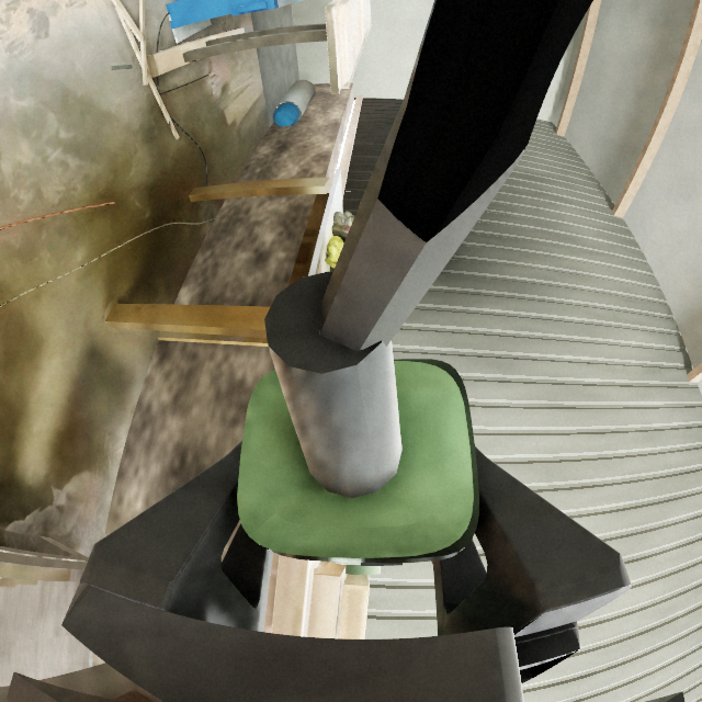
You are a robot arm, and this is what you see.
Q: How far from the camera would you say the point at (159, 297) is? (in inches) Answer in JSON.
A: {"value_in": 55.8}
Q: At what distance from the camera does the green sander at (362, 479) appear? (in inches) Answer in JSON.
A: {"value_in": 2.0}
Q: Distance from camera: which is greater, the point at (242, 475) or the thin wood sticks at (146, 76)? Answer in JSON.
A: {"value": "thin wood sticks at (146, 76)"}
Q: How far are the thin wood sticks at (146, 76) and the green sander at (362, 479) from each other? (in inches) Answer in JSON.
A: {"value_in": 63.6}
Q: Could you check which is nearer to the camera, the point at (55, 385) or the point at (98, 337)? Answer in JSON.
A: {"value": "point at (55, 385)"}
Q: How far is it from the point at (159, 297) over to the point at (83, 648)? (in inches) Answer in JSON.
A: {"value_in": 55.2}
